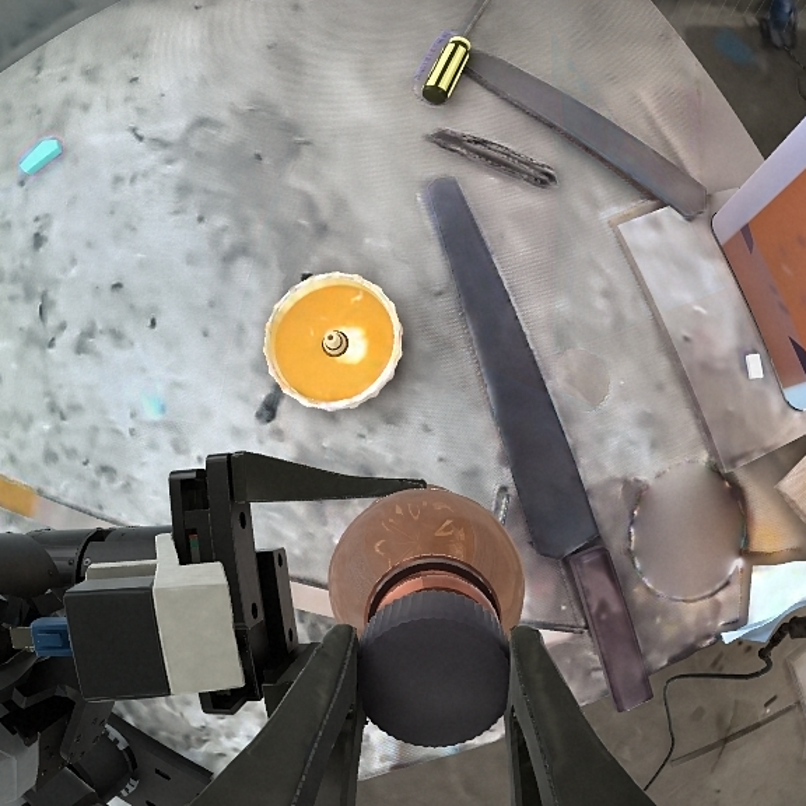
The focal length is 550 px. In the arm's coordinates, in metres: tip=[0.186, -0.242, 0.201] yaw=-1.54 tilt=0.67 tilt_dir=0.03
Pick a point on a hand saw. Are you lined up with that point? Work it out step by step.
Hand saw: at (532, 421)
Spot straight below the gripper: (442, 532)
Offset right in the image ≈ 0.062 m
Offset up in the image ≈ 0.077 m
Image right, in the arm's axes = (cos(yaw), sin(yaw)) = (cos(-1.54), sin(-1.54)) = (0.031, -1.000)
Image up, in the arm's axes = (-sin(yaw), cos(yaw)) = (1.000, 0.031)
Move = offset right × image right + offset up × image up = 0.062 × (0.031, -1.000) + 0.077 × (1.000, 0.031) = (0.079, -0.060) m
Target = tip + move = (0.186, -0.242) + (0.079, -0.060) = (0.265, -0.302) m
Length of the move = √(0.079² + (-0.060)²) = 0.099 m
Lined up (within 0.02 m)? 0.099 ≥ 0.02, so no
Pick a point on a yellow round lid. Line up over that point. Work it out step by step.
Yellow round lid: at (329, 360)
Spot straight below the gripper: (442, 532)
Offset right in the image ≈ -0.085 m
Offset up in the image ≈ 0.122 m
Image right, in the arm's axes = (cos(yaw), sin(yaw)) = (cos(-1.54), sin(-1.54)) = (0.031, -1.000)
Image up, in the arm's axes = (-sin(yaw), cos(yaw)) = (1.000, 0.031)
Move = offset right × image right + offset up × image up = -0.085 × (0.031, -1.000) + 0.122 × (1.000, 0.031) = (0.119, 0.089) m
Target = tip + move = (0.186, -0.242) + (0.119, 0.089) = (0.305, -0.153) m
Length of the move = √(0.119² + 0.089²) = 0.149 m
Lined up to begin with (within 0.02 m)? 0.149 ≥ 0.02, so no
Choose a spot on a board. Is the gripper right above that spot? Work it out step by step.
Board: at (726, 393)
Spot straight below the gripper: (442, 532)
Offset right in the image ≈ 0.218 m
Offset up in the image ≈ 0.099 m
Image right, in the arm's axes = (cos(yaw), sin(yaw)) = (cos(-1.54), sin(-1.54)) = (0.031, -1.000)
Image up, in the arm's axes = (-sin(yaw), cos(yaw)) = (1.000, 0.031)
Move = offset right × image right + offset up × image up = 0.218 × (0.031, -1.000) + 0.099 × (1.000, 0.031) = (0.106, -0.215) m
Target = tip + move = (0.186, -0.242) + (0.106, -0.215) = (0.292, -0.457) m
Length of the move = √(0.106² + (-0.215)²) = 0.240 m
Lined up (within 0.02 m)? 0.240 ≥ 0.02, so no
